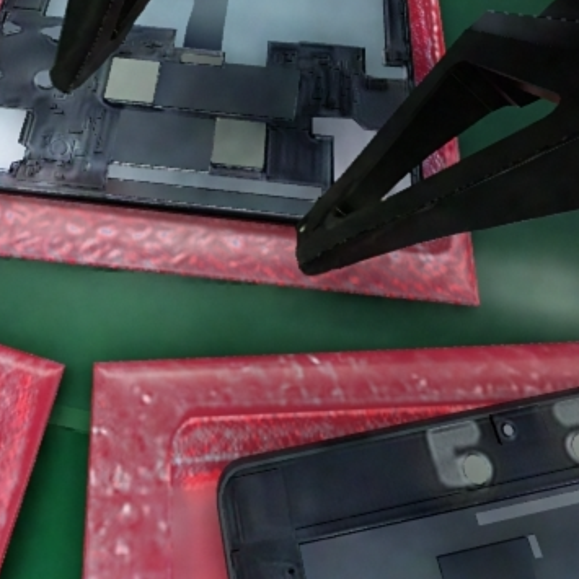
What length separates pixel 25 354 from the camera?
0.12 m

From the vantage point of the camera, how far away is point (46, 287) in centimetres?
13.2

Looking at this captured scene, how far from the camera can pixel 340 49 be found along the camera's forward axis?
0.15 meters

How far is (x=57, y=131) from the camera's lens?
0.12 m

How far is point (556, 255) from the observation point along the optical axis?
0.17m

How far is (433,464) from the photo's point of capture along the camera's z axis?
0.471 feet

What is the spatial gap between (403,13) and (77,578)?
0.21 metres

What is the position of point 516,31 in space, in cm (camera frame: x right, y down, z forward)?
(4.7, -5.7, 9.0)

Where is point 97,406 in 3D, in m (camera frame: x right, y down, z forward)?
(-0.058, 0.031, 0.130)

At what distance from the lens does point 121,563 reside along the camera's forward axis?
0.13 meters

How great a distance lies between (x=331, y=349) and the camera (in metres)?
0.15

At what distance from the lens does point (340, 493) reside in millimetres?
138

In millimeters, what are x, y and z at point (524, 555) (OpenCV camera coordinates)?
(52, 57, 145)

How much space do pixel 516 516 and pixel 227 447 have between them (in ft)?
0.24
